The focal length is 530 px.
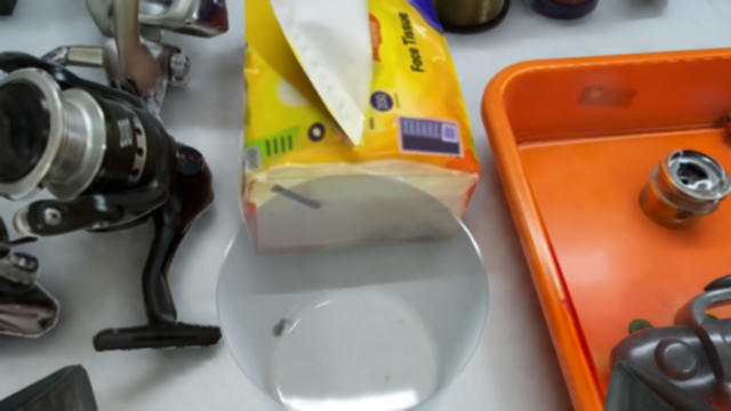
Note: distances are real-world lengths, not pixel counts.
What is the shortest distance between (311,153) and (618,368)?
0.159m

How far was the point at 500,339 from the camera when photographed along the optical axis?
248 mm

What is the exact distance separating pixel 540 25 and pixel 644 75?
0.343ft

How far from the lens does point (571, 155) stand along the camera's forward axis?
12.09 inches

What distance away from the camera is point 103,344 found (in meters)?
0.206

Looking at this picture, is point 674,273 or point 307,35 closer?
point 307,35

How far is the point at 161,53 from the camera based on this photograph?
305 millimetres

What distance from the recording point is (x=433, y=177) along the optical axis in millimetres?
235

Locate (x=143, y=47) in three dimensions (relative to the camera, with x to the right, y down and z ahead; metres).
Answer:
(-0.115, -0.082, 0.275)

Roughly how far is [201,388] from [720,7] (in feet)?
1.425

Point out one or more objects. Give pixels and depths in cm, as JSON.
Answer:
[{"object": "spinning reel", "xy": [105, 134], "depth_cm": 21.6}, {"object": "clear container", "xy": [322, 328], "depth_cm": 24.6}]

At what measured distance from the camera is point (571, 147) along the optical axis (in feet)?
1.018

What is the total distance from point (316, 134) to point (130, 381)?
13.6cm

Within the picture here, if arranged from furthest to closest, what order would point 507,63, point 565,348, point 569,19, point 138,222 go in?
point 569,19, point 507,63, point 138,222, point 565,348

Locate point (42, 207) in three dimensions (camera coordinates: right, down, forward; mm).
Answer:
(-121, 1, 200)

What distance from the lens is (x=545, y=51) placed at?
0.362 m

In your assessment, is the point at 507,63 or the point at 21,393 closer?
the point at 21,393

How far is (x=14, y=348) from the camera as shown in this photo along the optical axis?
0.790 feet
